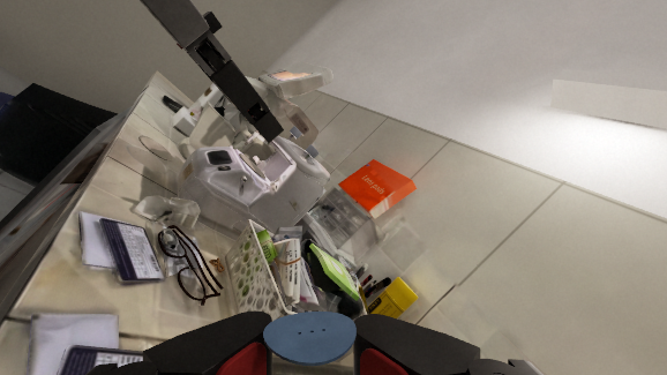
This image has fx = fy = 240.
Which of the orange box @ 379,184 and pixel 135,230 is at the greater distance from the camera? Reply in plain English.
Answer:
That would be the orange box @ 379,184.
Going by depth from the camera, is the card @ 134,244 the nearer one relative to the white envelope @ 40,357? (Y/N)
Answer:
N
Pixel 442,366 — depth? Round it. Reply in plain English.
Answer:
The depth is 10cm.
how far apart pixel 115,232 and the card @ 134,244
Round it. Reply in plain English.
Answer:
I get 2cm.
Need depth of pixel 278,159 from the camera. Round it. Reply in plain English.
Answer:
Somewhere near 61cm.
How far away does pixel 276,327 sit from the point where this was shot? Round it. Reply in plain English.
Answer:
12cm, roughly.
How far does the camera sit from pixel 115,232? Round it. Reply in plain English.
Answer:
27cm.
